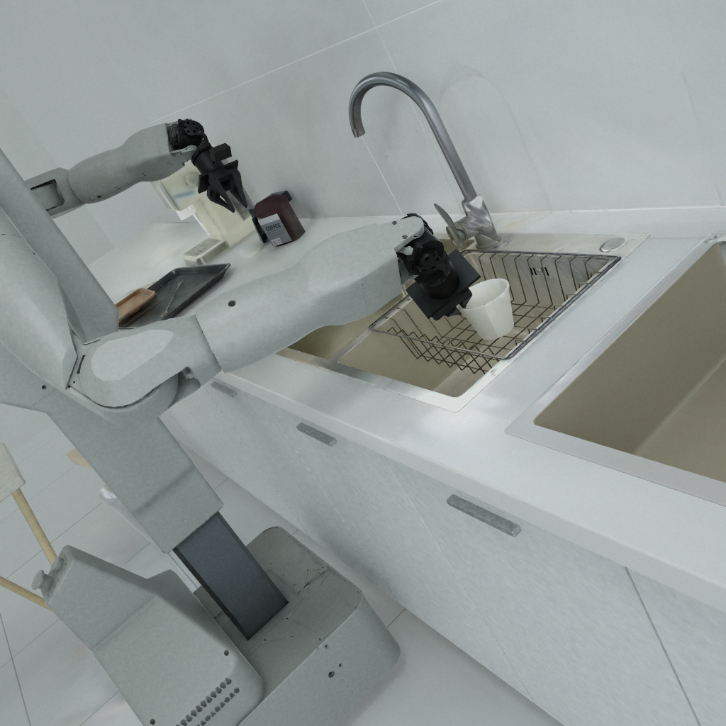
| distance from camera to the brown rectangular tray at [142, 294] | 2.31 m. |
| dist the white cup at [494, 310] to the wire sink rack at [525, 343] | 0.18 m. |
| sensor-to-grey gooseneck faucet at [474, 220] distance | 1.37 m. |
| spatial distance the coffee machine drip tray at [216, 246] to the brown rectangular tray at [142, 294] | 0.27 m. |
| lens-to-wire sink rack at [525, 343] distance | 1.05 m. |
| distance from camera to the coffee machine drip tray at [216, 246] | 2.37 m. |
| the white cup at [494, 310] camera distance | 1.22 m. |
